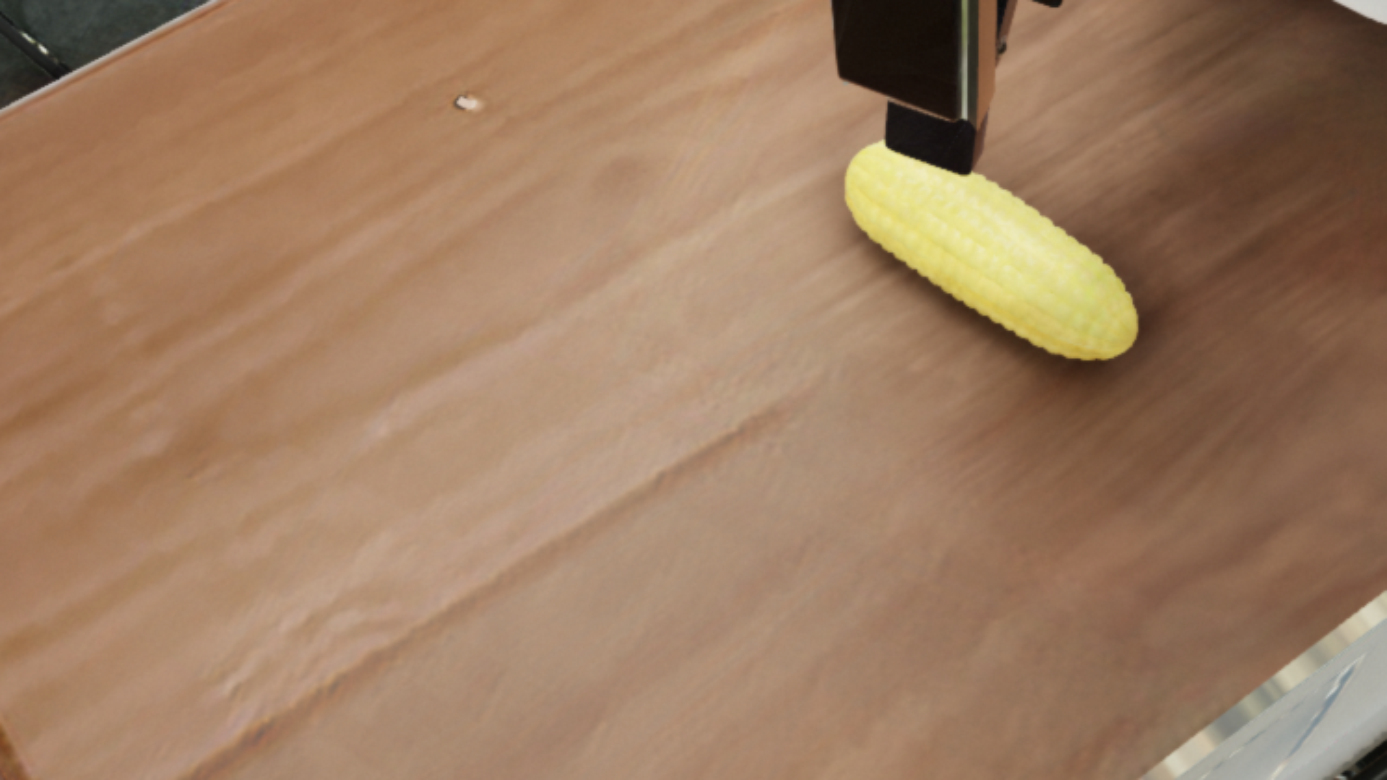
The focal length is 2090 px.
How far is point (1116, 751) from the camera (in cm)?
50.8
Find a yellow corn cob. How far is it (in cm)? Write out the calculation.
Position in the image: (1007, 283)
Opposite edges: (850, 161), (1134, 341)
Span in the image = sqrt((1134 - 850)^2 + (341 - 161)^2) = 336 px
Physical span ≈ 8.9 cm
Depth = focal length * physical span / span in the image = 2090 * 8.9 / 336 = 55.4 cm
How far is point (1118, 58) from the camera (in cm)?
59.9
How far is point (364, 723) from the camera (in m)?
0.509
